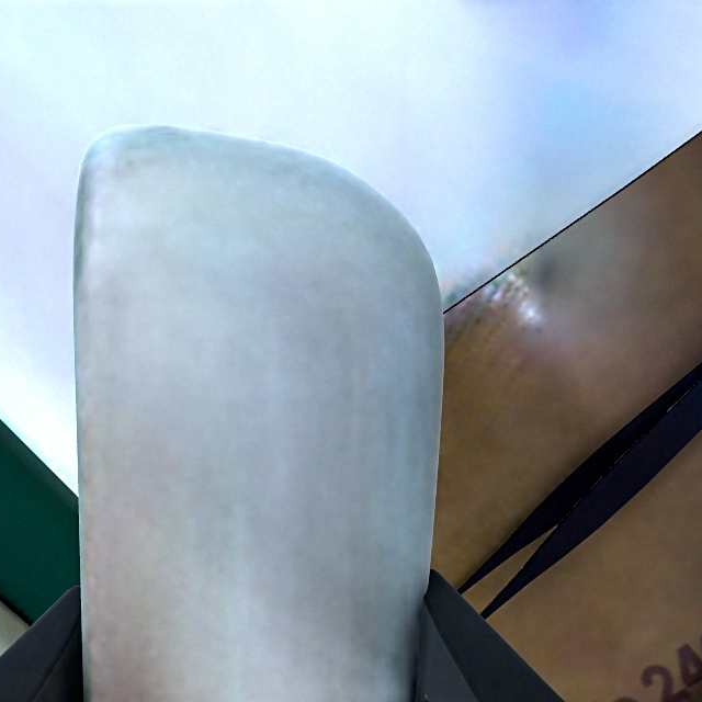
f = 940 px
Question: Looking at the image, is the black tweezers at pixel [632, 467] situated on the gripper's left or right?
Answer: right

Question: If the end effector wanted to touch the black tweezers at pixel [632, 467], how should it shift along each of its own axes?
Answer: 3.3 inches right, 1.7 inches down and 3.6 inches forward

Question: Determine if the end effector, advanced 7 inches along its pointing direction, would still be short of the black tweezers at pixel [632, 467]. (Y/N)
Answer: N

